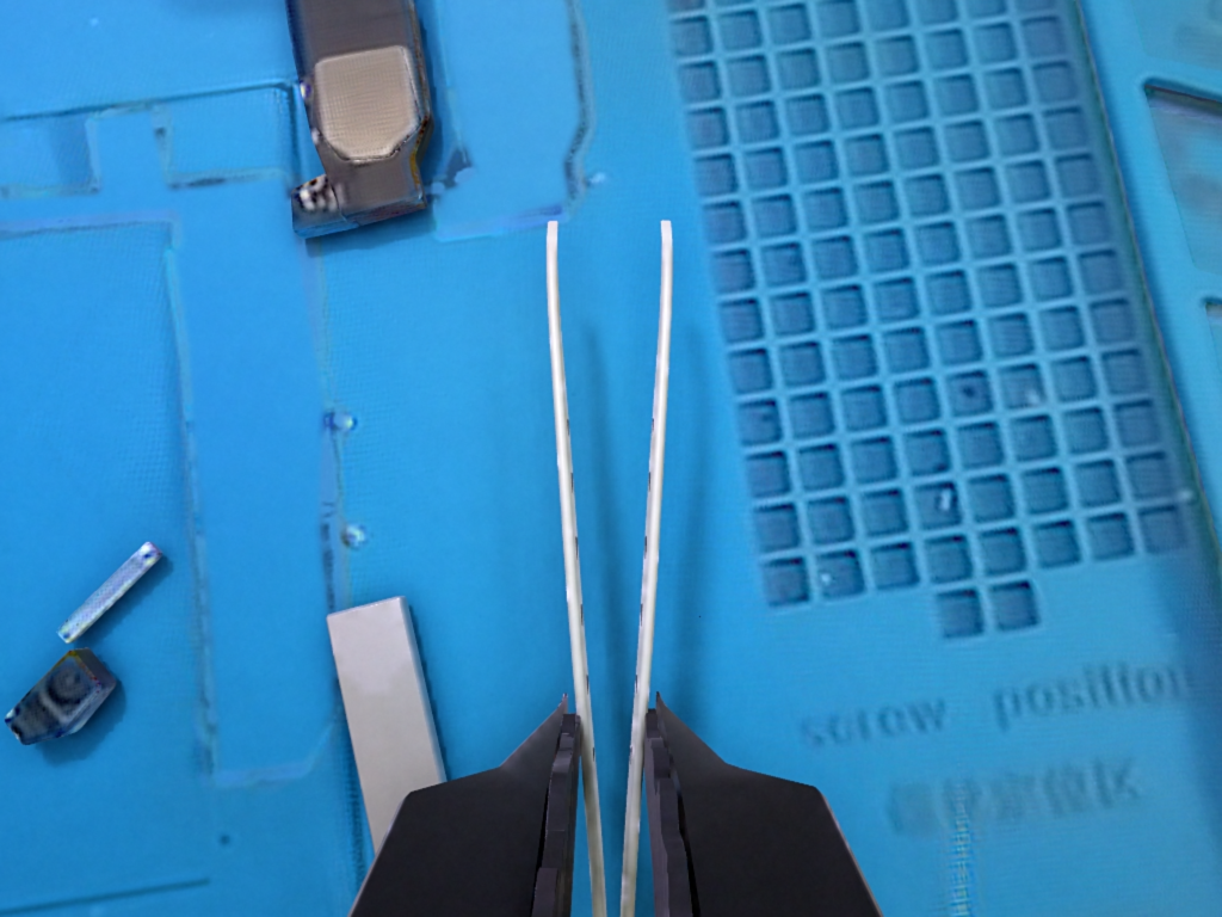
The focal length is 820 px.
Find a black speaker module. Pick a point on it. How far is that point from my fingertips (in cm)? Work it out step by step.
Where the fingertips would meet: at (612, 712), depth ≈ 10.2 cm
Black speaker module: at (382, 88), depth ≈ 12.5 cm
Forward = object depth − fingertip depth = 12.5 − 10.2 = 2.3 cm
Right of the fingertips ≈ -3.5 cm
Down from the fingertips ≈ -8.8 cm
Distance = √(forward² + right² + down²) = √(2.3² + (-3.5)² + (-8.8)²) = 9.7 cm
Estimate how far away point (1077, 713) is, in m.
0.118
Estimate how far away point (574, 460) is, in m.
0.123
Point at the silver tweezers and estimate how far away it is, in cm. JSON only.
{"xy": [579, 679], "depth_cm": 9.3}
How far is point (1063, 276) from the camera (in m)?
0.127
